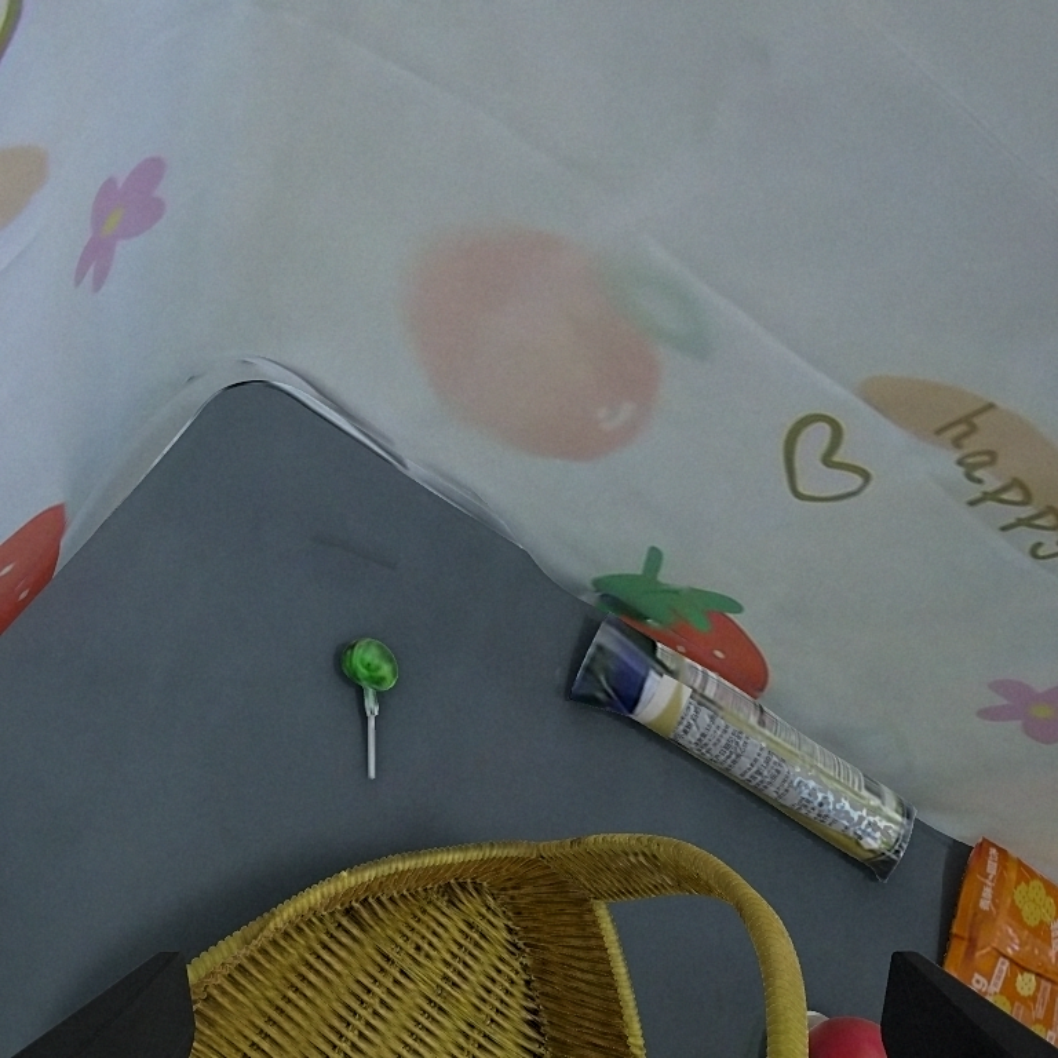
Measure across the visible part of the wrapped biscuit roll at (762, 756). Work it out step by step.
Physical span ≈ 27.3 cm
Edges: (586, 653), (907, 841)
Span in the image = √((907 - 586)² + (841 - 653)²) = 372 px
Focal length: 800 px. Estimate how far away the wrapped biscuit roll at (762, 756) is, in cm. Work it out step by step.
Distance = focal length · physical span / span in the image = 800 · 27.3 / 372 = 58.7 cm
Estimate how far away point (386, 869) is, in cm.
38.5
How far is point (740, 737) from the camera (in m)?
0.553
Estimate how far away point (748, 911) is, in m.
0.275
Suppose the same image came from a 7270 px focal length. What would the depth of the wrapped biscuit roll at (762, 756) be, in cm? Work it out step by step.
Distance = focal length · physical span / span in the image = 7270 · 27.3 / 372 = 533.5 cm
